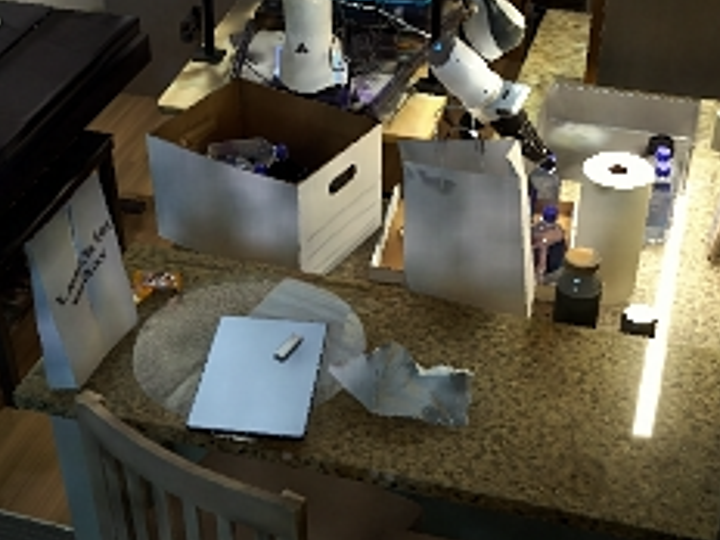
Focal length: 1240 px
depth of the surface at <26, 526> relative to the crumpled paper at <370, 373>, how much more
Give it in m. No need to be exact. 1.1 meters
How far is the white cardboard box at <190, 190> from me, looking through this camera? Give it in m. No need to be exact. 2.6 meters
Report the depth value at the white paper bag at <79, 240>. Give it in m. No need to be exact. 2.1 meters
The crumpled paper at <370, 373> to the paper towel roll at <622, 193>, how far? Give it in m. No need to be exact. 0.6 meters
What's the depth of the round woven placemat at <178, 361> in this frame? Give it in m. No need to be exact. 2.2 meters
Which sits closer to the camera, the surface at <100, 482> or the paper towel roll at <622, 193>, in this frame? the surface at <100, 482>
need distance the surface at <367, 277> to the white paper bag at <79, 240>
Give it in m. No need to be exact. 0.7 meters
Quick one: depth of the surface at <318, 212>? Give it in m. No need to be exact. 2.5 meters
